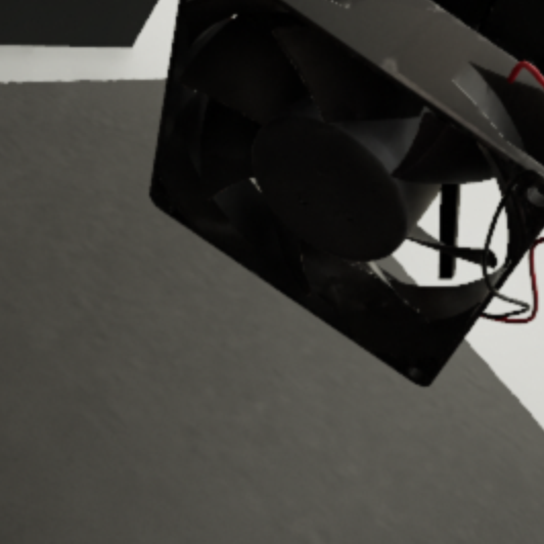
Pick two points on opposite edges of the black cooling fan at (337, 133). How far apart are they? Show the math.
Physical size: about 9.5 cm
Edge pixels: (174, 25), (533, 264)
Size in pixels = sqrt((533 - 174)^2 + (264 - 25)^2) = 431 px
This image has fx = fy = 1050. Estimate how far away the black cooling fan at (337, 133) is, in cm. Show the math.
Depth = focal length * physical size / size in pixels = 1050 * 9.5 / 431 = 23.1 cm
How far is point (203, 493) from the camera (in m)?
0.443
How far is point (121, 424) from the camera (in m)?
0.441
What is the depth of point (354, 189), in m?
0.241
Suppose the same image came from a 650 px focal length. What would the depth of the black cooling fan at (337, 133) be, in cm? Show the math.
Depth = focal length * physical size / size in pixels = 650 * 9.5 / 431 = 14.3 cm
